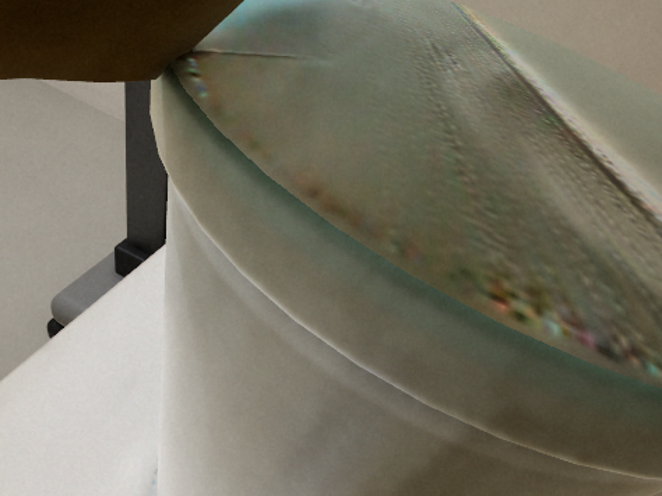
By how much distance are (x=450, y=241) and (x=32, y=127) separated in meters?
2.143

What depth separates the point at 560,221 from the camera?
0.183 feet

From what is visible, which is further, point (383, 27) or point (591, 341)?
point (383, 27)

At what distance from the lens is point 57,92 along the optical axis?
80.18 inches

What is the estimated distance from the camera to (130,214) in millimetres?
1028

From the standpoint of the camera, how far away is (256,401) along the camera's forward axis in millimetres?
67

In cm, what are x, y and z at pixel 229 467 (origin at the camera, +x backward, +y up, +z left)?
(-8.2, -4.3, 2.0)

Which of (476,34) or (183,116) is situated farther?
(476,34)

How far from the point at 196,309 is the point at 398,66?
0.051 m

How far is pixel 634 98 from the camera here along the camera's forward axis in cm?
11.7

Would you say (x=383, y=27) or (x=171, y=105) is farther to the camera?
(x=383, y=27)

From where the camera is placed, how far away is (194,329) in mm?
74

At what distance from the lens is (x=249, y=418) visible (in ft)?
0.230

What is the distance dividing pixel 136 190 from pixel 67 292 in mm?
294

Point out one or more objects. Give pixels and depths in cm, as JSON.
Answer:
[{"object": "plastic jar", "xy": [490, 289], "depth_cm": 4.1}]

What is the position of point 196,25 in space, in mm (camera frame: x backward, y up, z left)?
(-54, 23, 15)

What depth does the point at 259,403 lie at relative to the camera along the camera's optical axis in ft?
0.217

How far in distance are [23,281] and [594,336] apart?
4.901 feet
